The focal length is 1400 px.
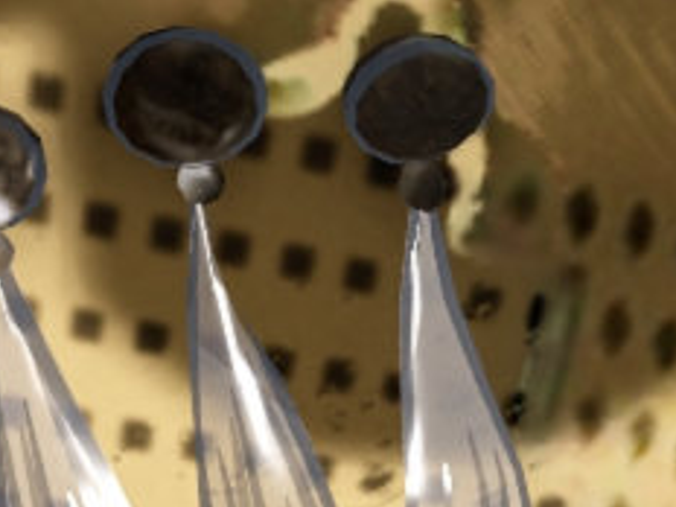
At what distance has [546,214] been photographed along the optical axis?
233mm

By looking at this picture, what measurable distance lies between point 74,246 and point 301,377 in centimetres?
4.4

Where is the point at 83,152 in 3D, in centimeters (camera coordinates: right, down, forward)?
(-4.0, -1.6, 23.0)

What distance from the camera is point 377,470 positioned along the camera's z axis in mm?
253

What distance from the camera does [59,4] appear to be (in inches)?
8.68

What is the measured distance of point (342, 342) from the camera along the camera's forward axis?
0.243 m

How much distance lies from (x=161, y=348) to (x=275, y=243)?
0.028 m

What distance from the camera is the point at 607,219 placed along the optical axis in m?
0.233

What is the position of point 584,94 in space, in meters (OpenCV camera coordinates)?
(0.040, -0.026, 0.224)

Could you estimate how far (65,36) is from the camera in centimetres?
22.3

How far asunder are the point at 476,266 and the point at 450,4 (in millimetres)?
45

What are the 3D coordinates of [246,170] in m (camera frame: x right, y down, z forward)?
(-0.015, -0.013, 0.231)

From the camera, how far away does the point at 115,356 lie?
24.5cm

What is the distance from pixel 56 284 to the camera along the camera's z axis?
0.786ft

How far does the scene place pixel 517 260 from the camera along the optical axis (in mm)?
236
